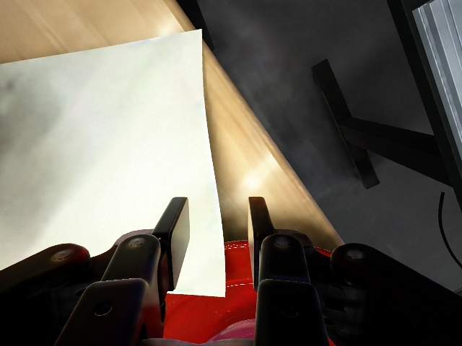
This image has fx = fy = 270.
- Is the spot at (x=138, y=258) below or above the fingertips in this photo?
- below
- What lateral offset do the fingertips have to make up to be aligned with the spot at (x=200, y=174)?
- left: 0.013 m
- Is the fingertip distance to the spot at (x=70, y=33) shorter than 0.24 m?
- yes
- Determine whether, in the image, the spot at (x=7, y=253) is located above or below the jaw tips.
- below
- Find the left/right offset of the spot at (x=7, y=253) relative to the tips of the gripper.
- left: 0.158 m
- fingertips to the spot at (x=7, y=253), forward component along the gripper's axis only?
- 0.059 m
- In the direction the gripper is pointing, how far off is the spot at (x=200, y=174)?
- 0.048 m
